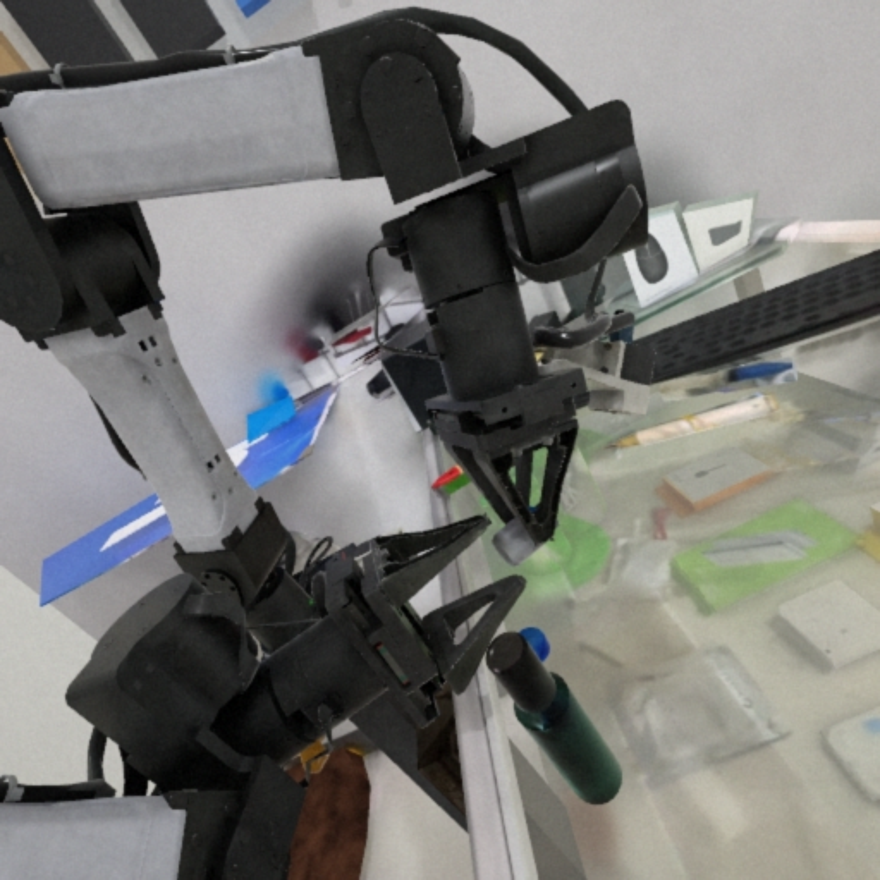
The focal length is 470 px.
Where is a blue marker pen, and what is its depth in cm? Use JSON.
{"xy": [757, 377], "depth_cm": 42.8}
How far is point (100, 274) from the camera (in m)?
0.30
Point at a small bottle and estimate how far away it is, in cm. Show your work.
Pixel: (511, 552)
Edge pixels: (505, 526), (530, 556)
Apparent size = √((530 - 505)² + (556 - 526)²) = 39 px
True size ≈ 2.4 cm
Depth = focal length · true size / apparent size = 470 · 2.4 / 39 = 28.9 cm
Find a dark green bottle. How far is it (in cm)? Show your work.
Pixel: (564, 745)
Edge pixels: (550, 759), (594, 726)
Apparent size = √((594 - 550)² + (759 - 726)²) = 55 px
True size ≈ 2.7 cm
Depth = focal length · true size / apparent size = 470 · 2.7 / 55 = 23.1 cm
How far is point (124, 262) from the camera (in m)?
0.32
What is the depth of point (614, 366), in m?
0.30
